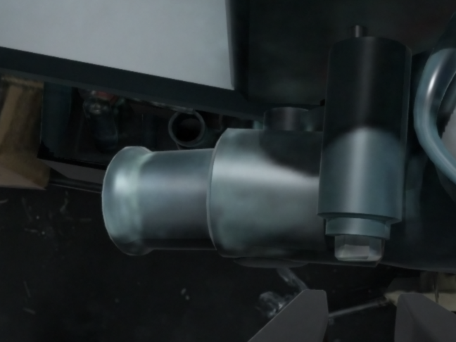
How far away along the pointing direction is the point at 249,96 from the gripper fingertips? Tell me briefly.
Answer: 62 mm ahead.
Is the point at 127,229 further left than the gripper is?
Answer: yes
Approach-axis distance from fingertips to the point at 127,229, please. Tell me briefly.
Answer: The point at 127,229 is 22 mm ahead.
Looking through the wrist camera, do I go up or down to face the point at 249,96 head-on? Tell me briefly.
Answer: The gripper should go up.
